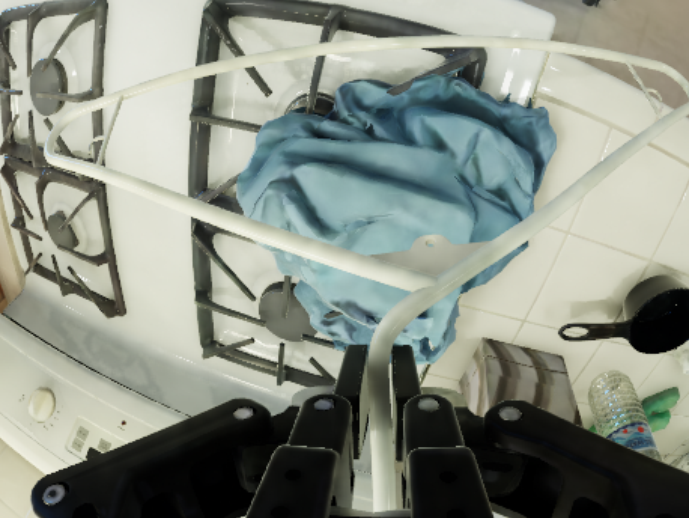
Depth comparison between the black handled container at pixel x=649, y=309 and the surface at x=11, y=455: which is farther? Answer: The surface at x=11, y=455
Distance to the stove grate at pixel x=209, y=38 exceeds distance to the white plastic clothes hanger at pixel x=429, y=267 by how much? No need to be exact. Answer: 0.18 m
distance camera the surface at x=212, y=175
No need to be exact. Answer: 0.40 m
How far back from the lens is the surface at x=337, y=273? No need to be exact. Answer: 0.30 m
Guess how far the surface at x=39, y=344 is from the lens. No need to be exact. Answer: 0.46 m
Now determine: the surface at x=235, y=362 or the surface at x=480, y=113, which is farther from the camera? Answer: The surface at x=235, y=362
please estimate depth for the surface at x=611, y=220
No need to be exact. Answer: 0.31 m
